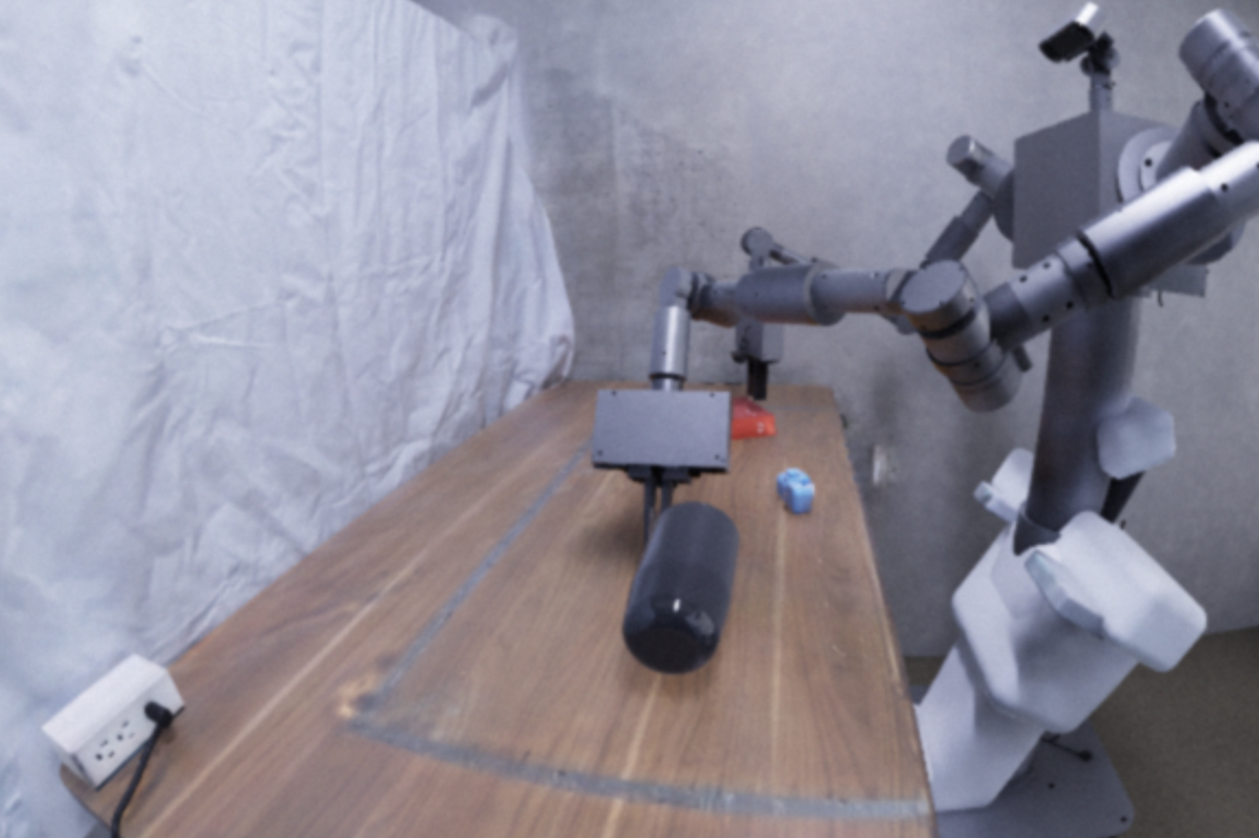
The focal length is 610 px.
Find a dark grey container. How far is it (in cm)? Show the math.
Pixel: (697, 569)
Edge pixels: (635, 574), (731, 602)
Apparent size = sqrt((731 - 635)**2 + (602 - 574)**2) = 100 px
Physical size ~ 8.8 cm
Depth = focal length * physical size / apparent size = 610 * 8.8 / 100 = 53.7 cm
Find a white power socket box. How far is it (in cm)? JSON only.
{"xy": [101, 727], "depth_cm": 28.5}
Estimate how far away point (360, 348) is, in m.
0.82
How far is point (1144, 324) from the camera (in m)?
1.41
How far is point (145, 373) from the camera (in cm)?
41.7
